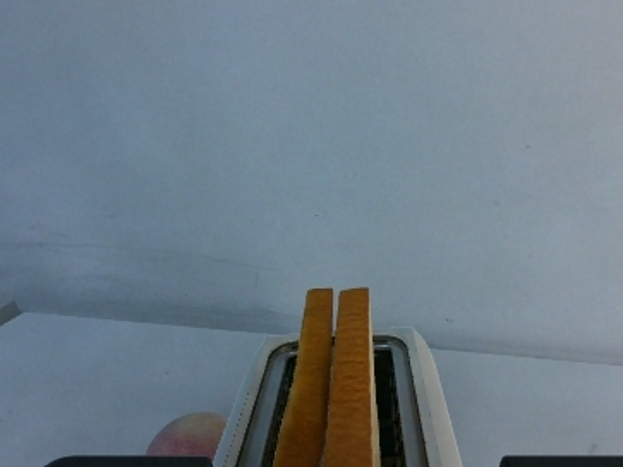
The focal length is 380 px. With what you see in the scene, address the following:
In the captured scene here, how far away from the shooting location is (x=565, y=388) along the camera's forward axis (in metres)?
0.373

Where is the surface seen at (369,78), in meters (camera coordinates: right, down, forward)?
(0.062, -0.152, 0.381)

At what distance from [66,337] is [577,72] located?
74.5 cm

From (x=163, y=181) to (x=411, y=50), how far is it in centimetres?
34.2

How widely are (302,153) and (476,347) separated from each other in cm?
32.2

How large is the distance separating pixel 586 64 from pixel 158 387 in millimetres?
571

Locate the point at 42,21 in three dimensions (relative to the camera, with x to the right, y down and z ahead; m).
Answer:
(-0.297, -0.238, 0.493)

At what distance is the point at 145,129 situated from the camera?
0.502 m

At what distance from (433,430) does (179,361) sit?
0.427 metres

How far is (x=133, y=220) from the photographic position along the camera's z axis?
1.876 ft

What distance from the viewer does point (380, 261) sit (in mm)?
457

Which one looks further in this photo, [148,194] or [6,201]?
[6,201]

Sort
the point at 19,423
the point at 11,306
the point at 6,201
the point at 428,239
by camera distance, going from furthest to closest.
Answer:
1. the point at 11,306
2. the point at 6,201
3. the point at 19,423
4. the point at 428,239

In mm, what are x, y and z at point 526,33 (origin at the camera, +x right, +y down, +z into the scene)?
(190, -173, 318)

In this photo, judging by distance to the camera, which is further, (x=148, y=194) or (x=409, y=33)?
(x=148, y=194)

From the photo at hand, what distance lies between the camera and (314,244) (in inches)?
18.92

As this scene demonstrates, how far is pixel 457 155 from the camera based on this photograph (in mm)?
377

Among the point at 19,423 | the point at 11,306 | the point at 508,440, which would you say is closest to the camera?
the point at 508,440

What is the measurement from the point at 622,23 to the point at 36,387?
2.446 ft

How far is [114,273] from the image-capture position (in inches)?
24.89

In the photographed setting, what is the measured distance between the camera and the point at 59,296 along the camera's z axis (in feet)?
2.307

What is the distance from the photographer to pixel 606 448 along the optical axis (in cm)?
30.5

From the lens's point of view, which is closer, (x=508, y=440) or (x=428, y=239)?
(x=508, y=440)
